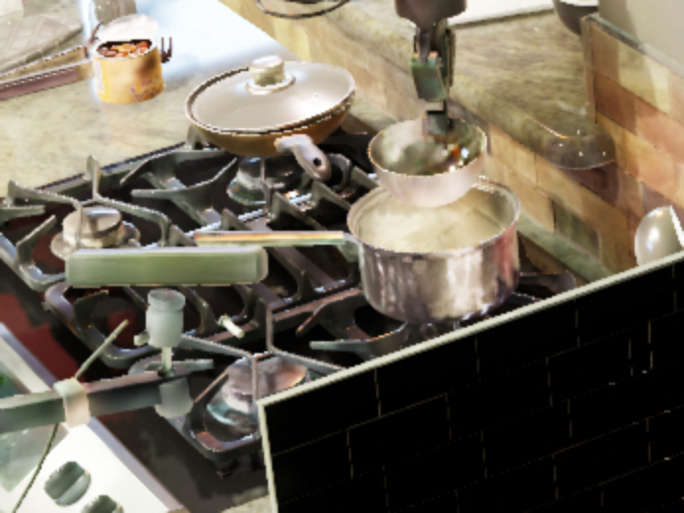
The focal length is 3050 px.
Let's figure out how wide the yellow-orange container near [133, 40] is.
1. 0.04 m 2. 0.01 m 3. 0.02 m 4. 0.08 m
4
